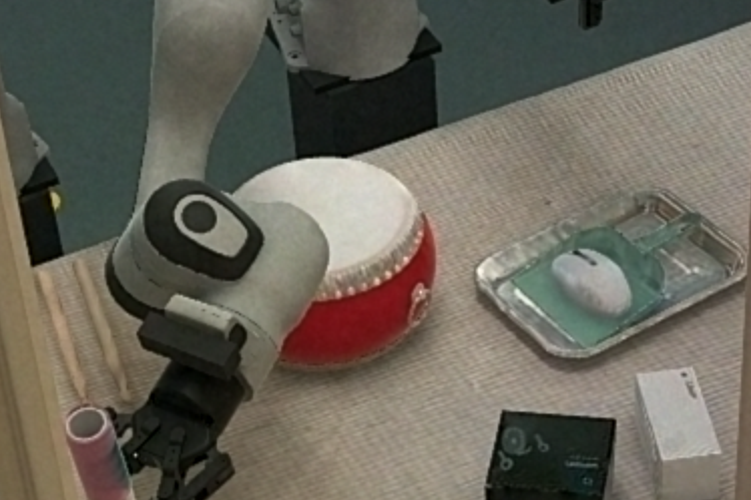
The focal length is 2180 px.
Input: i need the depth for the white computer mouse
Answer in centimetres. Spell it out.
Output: two hundred twenty-seven centimetres
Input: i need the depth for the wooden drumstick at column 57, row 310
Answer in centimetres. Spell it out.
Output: two hundred thirty-eight centimetres
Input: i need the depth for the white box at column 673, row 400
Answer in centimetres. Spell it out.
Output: two hundred ten centimetres
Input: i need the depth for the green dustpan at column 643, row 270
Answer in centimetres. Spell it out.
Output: two hundred thirty-two centimetres
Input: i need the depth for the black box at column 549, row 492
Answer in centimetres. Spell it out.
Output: two hundred one centimetres
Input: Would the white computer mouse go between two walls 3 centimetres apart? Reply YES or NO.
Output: NO
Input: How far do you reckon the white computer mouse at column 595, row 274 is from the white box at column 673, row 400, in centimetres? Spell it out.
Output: twenty-three centimetres
